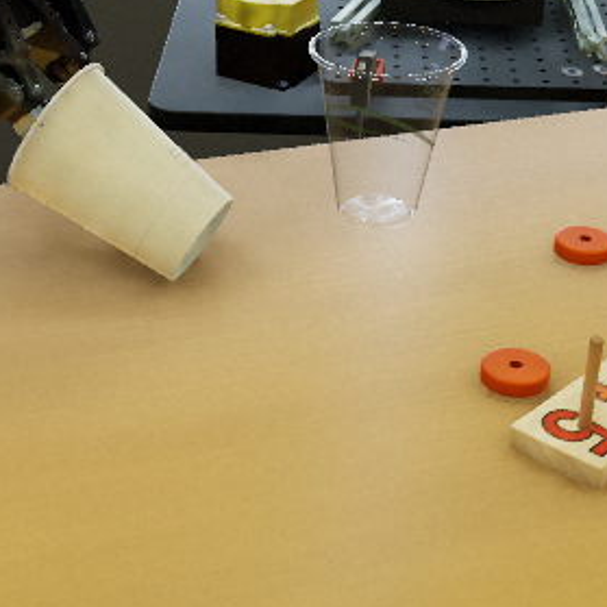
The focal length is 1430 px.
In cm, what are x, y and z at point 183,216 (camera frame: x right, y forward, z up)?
(-6.8, 81.2, 4.9)

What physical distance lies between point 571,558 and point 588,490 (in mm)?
54

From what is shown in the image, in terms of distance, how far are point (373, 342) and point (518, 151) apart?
0.293 m

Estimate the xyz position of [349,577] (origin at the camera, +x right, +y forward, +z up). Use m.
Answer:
(0.020, 0.623, -0.121)

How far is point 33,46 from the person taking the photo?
845 mm

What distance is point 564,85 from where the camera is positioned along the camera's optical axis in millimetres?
1241

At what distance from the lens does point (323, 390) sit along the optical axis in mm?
754

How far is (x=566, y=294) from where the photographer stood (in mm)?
854

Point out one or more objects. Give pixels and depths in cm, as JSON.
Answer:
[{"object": "white paper cup", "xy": [144, 194], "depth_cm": 80.9}, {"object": "clear plastic cup", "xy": [392, 59], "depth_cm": 93.0}, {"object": "orange ring", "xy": [599, 253], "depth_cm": 88.1}]

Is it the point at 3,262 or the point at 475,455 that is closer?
the point at 475,455

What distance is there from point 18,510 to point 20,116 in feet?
0.810

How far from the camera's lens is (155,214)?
811 millimetres

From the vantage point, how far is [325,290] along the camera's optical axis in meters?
0.849

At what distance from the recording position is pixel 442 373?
30.45 inches

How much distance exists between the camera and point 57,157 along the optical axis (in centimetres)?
80.7

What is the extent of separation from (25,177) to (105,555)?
274mm
